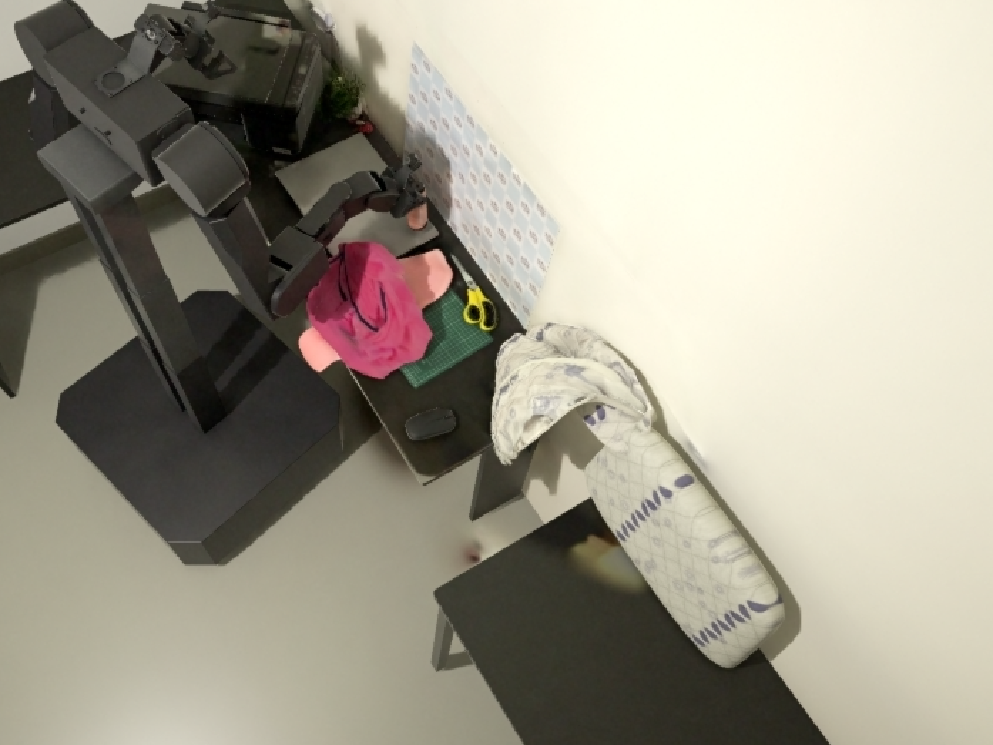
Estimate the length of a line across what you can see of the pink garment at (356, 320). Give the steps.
Real size ≈ 22.0 cm
Opposite edges: (329, 344), (404, 279)
Apparent size = √((404 - 329)² + (344 - 279)²) = 99 px
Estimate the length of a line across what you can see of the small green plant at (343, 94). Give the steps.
Real size ≈ 10.4 cm
Opposite edges: (319, 99), (360, 92)
Apparent size = √((360 - 319)² + (99 - 92)²) = 42 px
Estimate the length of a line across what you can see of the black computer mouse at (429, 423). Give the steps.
Real size ≈ 10.9 cm
Opposite edges: (406, 430), (454, 417)
Apparent size = √((454 - 406)² + (430 - 417)²) = 50 px
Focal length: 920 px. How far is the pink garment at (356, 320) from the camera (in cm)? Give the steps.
Distance = focal length × real size / apparent size = 920 × 22.0 / 99 = 204.4 cm
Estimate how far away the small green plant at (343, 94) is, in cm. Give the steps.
Distance = focal length × real size / apparent size = 920 × 10.4 / 42 = 227.8 cm
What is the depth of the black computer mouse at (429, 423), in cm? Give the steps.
Distance = focal length × real size / apparent size = 920 × 10.9 / 50 = 200.6 cm
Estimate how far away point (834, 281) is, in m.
1.21
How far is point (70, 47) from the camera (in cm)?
158.4
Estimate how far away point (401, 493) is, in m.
2.73
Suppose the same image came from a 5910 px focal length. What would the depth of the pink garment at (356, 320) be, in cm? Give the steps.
Distance = focal length × real size / apparent size = 5910 × 22.0 / 99 = 1313.3 cm
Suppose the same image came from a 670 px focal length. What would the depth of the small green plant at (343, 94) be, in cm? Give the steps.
Distance = focal length × real size / apparent size = 670 × 10.4 / 42 = 165.9 cm
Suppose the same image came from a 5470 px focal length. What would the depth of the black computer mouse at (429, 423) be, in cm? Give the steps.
Distance = focal length × real size / apparent size = 5470 × 10.9 / 50 = 1192.5 cm
